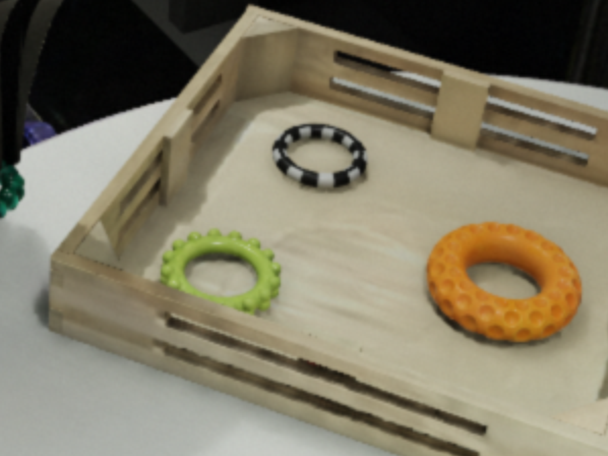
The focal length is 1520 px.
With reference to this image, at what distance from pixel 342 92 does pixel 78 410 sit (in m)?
0.32

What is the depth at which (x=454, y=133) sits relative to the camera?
3.223 feet

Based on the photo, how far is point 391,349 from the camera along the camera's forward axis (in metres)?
0.84

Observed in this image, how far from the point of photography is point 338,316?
852 mm

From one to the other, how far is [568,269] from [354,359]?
0.18 m

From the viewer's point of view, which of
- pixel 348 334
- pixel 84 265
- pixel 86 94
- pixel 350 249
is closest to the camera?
pixel 84 265

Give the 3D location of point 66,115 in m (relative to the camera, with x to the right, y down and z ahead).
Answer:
(-0.180, -0.085, 1.142)

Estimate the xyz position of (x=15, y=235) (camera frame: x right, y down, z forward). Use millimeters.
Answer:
(-167, 4, 876)

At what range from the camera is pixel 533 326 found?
0.84 m

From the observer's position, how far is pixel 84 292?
0.79m

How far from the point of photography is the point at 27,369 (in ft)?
2.61

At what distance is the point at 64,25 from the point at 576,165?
472mm

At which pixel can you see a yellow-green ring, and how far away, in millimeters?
(249,255), 869 millimeters

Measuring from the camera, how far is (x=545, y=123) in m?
0.96

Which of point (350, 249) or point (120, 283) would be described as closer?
point (120, 283)

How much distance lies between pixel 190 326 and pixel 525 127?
293mm

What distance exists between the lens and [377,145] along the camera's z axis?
3.214 ft

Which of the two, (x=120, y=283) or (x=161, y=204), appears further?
(x=161, y=204)

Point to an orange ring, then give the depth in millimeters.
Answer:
[548,263], 875 millimeters

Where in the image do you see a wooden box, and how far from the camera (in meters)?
(299,357), 0.764 meters
